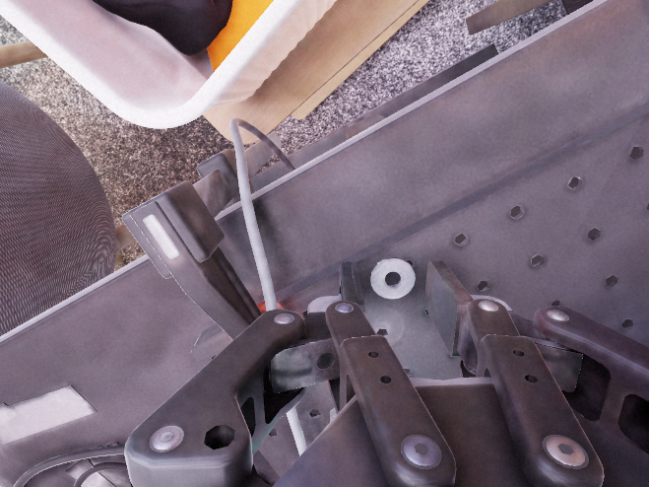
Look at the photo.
point-to-point distance the clamp at 172,221–the metal washer at 408,273	9.9cm
the metal washer width across	1.9cm
